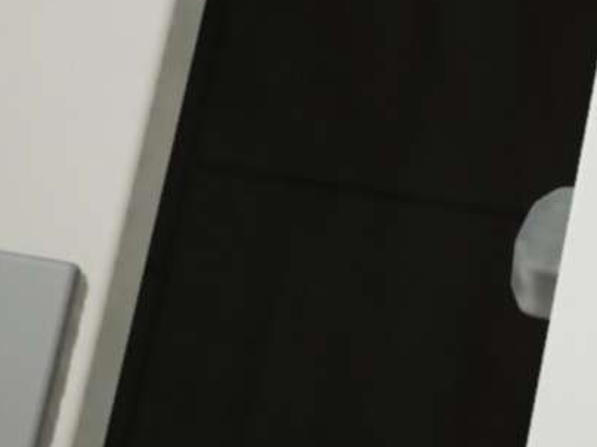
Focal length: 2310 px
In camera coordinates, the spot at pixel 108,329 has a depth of 507 millimetres.
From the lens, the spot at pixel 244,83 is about 972 millimetres away.
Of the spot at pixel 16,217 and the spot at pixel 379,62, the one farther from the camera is the spot at pixel 379,62.
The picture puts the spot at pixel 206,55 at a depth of 978 millimetres.
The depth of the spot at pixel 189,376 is 945 millimetres.
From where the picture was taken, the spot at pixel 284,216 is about 954 millimetres away.
